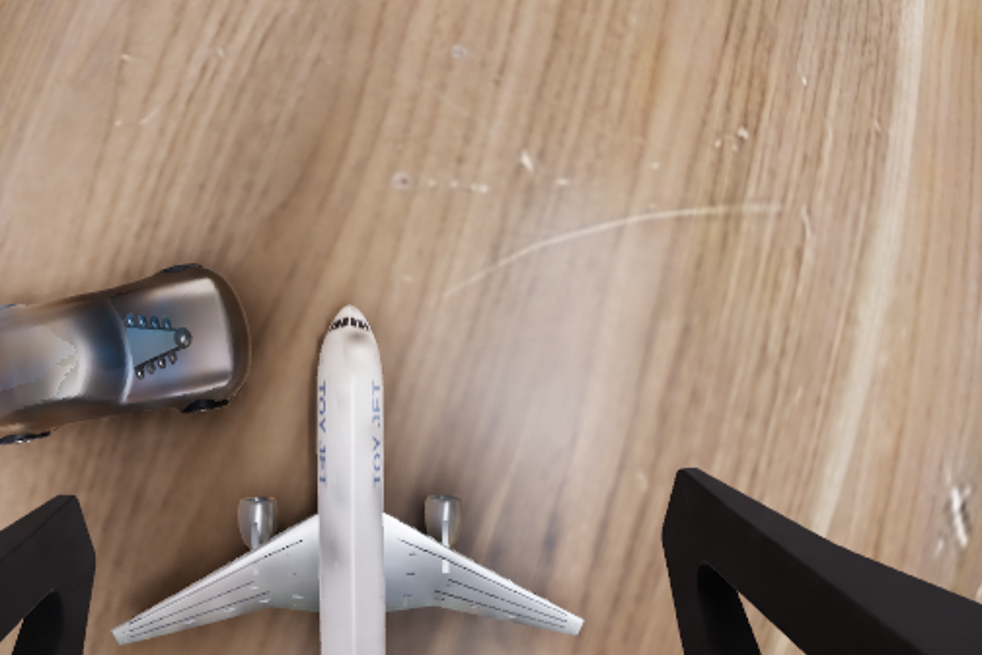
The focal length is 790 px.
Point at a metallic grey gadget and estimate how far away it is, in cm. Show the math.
Location: (92, 359)
Edge pixels: (87, 292), (109, 416)
Size in the image = √((109 − 87)² + (416 − 292)²) = 126 px
Physical size ≈ 3.5 cm
Distance from the camera = focal length × physical size ÷ size in the image = 790 × 3.5 ÷ 126 = 21.9 cm
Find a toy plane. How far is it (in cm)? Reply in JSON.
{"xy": [353, 570], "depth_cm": 19.5}
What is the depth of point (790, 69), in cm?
23.8
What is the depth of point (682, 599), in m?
0.105
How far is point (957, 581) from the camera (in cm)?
22.2
